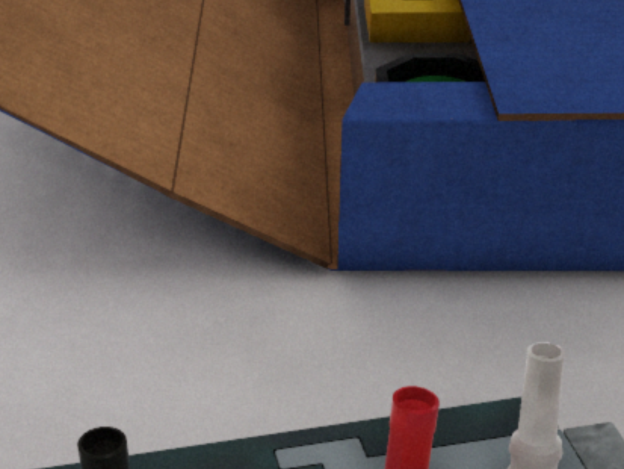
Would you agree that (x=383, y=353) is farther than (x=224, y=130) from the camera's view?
No

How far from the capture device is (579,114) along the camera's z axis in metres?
0.366

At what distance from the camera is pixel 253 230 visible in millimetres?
388

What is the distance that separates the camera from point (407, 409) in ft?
0.565

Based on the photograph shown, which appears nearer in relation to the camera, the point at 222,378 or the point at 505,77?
the point at 222,378

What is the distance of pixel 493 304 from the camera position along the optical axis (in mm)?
383

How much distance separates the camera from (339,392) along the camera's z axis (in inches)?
13.52

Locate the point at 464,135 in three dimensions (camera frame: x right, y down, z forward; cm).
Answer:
(4.9, -3.2, 37.0)

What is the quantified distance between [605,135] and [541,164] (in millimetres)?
21

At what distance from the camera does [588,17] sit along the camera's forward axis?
43.2 cm

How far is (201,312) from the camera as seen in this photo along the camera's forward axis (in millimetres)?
376

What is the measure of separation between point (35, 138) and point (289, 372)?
0.188 m

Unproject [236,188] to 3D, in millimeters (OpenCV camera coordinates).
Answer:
(-27, -16, 403)

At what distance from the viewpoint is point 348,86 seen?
0.515 m

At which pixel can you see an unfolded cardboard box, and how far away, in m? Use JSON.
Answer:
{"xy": [381, 186], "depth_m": 0.379}

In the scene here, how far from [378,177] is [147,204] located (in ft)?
0.335

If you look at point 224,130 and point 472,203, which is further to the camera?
point 224,130
